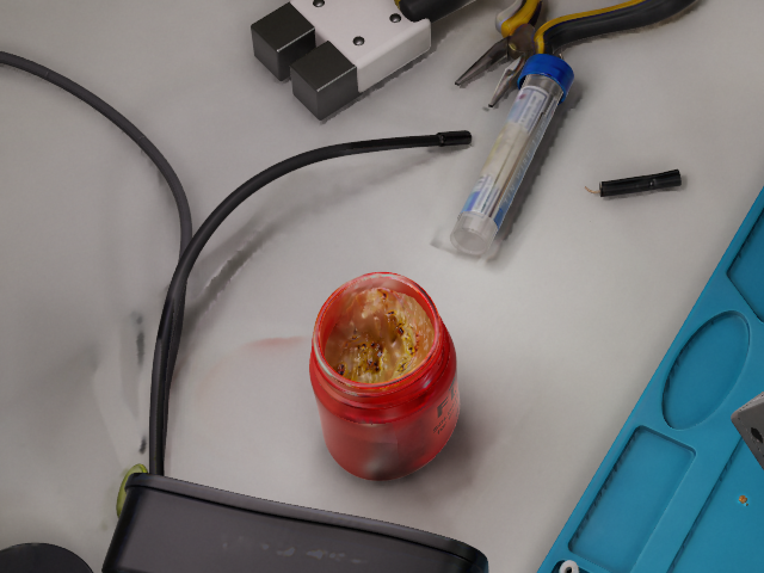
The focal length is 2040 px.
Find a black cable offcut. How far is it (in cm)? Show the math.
Position in the image: (620, 188)
Opposite edges: (590, 192), (680, 177)
Size in the image = sqrt((680 - 590)^2 + (192 - 177)^2) = 91 px
True size ≈ 3.8 cm
Distance from the camera = focal length * true size / size in the image = 2040 * 3.8 / 91 = 85.2 cm
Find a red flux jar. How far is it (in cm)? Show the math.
Position in the image: (402, 353)
Opposite edges: (361, 274), (408, 474)
Size in the image = sqrt((408 - 361)^2 + (474 - 274)^2) = 205 px
True size ≈ 8.1 cm
Distance from the camera = focal length * true size / size in the image = 2040 * 8.1 / 205 = 80.6 cm
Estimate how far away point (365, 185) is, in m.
0.856
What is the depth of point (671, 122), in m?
0.870
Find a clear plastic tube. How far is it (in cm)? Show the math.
Position in the image: (523, 119)
Opposite edges: (487, 156), (525, 174)
Size in the image = sqrt((525 - 487)^2 + (174 - 156)^2) = 42 px
True size ≈ 1.7 cm
Distance from the camera = focal length * true size / size in the image = 2040 * 1.7 / 42 = 82.6 cm
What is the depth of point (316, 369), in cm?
74.7
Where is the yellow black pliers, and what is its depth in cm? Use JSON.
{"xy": [602, 19], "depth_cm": 88.4}
